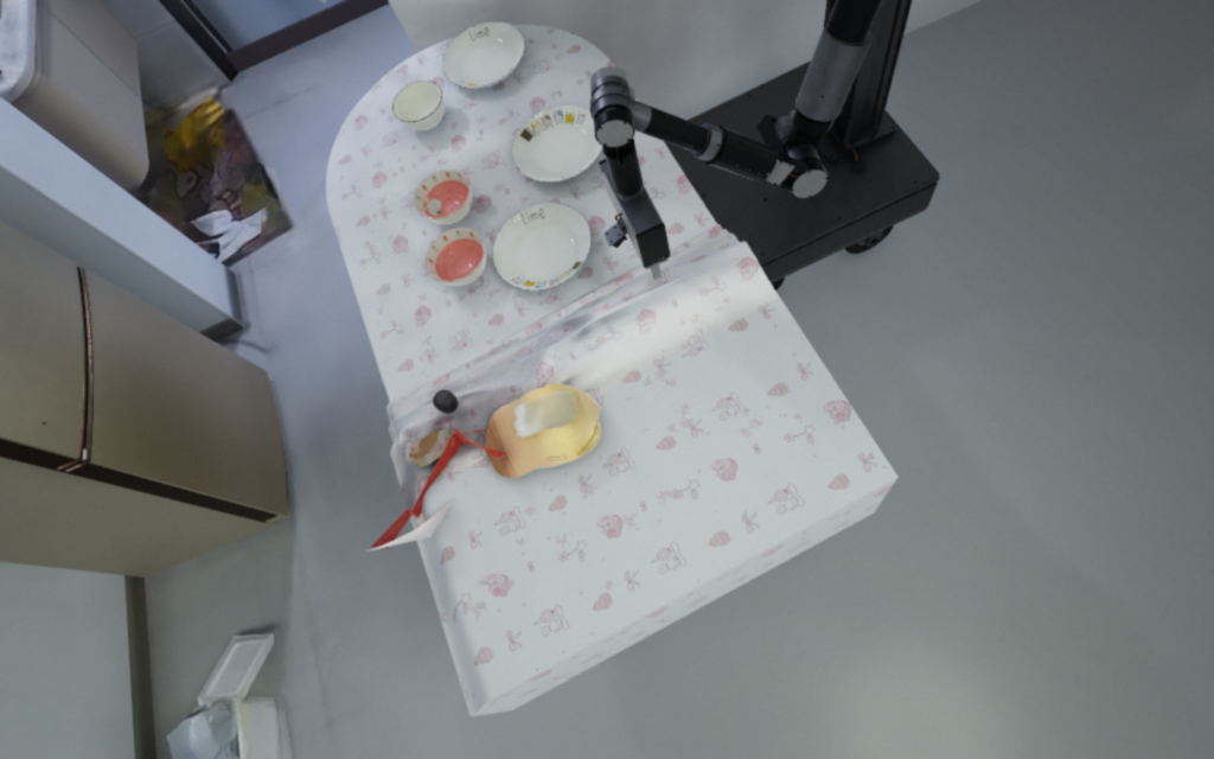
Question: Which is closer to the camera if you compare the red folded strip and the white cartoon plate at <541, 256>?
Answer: red folded strip

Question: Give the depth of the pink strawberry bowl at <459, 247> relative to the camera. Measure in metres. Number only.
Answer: 1.37

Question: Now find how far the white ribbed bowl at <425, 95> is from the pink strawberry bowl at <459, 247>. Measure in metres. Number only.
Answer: 0.44

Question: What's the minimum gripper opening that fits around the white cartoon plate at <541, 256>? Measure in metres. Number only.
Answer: 0.20

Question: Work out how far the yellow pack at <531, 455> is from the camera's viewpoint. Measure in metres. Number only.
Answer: 1.06

